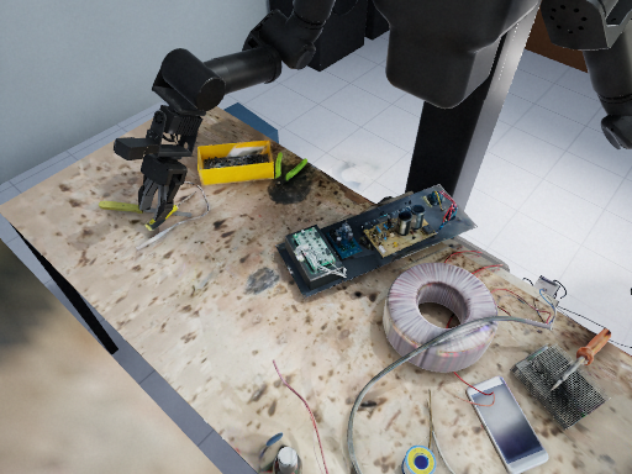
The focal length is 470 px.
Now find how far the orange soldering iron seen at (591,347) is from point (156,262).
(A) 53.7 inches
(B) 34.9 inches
B
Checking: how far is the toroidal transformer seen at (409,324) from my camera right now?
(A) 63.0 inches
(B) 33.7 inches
B
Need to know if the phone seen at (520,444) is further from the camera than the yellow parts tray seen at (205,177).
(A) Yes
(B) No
B
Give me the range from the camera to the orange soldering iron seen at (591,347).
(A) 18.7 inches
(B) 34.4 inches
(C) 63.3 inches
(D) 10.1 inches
B
